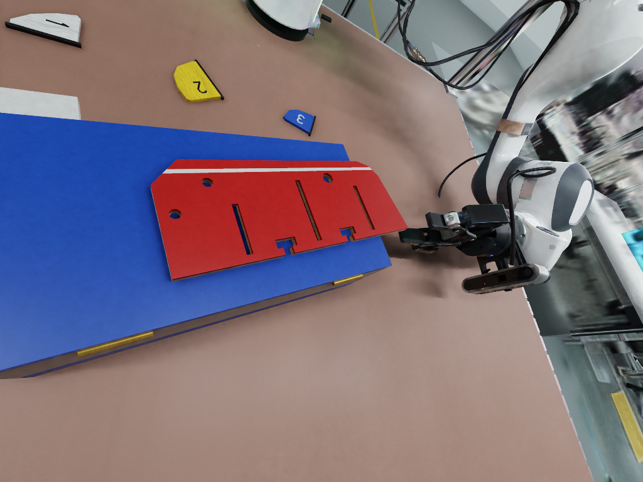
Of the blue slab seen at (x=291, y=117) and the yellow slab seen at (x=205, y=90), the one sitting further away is the blue slab.
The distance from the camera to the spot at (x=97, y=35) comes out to 364 mm.
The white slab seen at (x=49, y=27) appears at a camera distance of 331 mm.
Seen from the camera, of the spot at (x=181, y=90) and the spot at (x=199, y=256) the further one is the spot at (x=181, y=90).
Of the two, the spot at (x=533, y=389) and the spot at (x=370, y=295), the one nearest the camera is the spot at (x=370, y=295).
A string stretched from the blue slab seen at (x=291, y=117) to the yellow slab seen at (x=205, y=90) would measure 144 mm.
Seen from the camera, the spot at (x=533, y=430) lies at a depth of 480 mm.
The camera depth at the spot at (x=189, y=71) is 410 mm.
